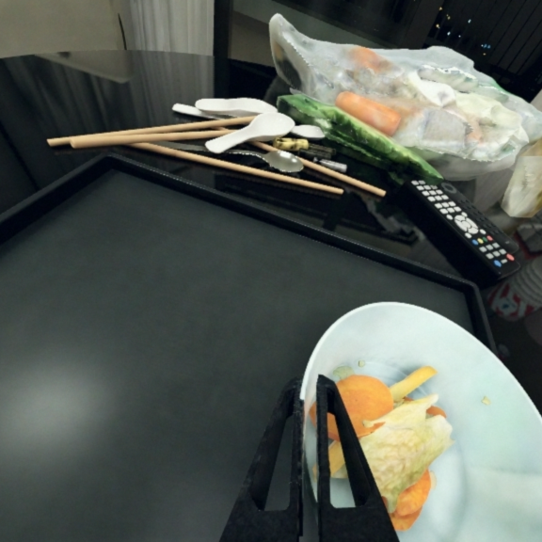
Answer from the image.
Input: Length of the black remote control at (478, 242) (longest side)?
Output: 16.2 cm
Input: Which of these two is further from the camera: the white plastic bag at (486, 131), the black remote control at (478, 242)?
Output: The white plastic bag
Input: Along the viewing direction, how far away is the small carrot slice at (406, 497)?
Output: 11.5 cm
